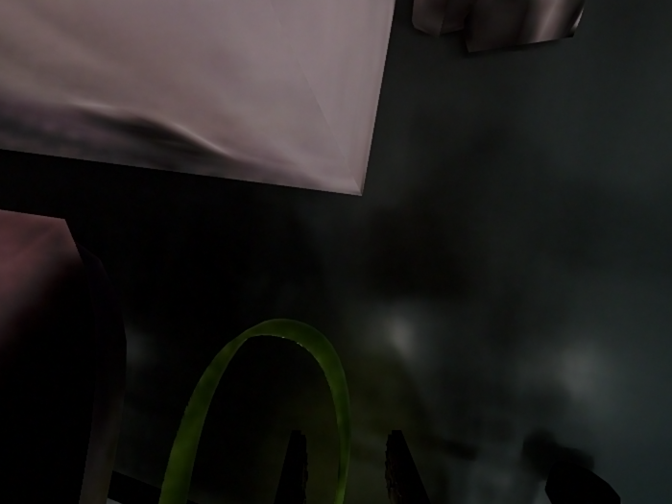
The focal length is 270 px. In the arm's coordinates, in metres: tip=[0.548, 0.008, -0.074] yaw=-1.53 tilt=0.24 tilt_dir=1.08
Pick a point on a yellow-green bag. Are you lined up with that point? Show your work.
Yellow-green bag: at (197, 405)
Going straight down, the gripper lands at: (349, 436)
Error right in the image ≈ -0.074 m
Error up in the image ≈ 0.016 m
Image right, in the arm's axes = (cos(yaw), sin(yaw)) = (cos(-1.53), sin(-1.53)) = (0.041, -0.999)
Image up, in the arm's axes = (-sin(yaw), cos(yaw)) = (0.999, 0.041)
Move = error right × image right + error up × image up = -0.074 × (0.041, -0.999) + 0.016 × (0.999, 0.041) = (0.013, 0.075) m
Goal = tip + move = (0.548, 0.008) + (0.013, 0.075) = (0.561, 0.083) m
Distance to move = √(0.013² + 0.075²) = 0.076 m
Lined up (within 0.02 m)? 0.076 ≥ 0.02, so no
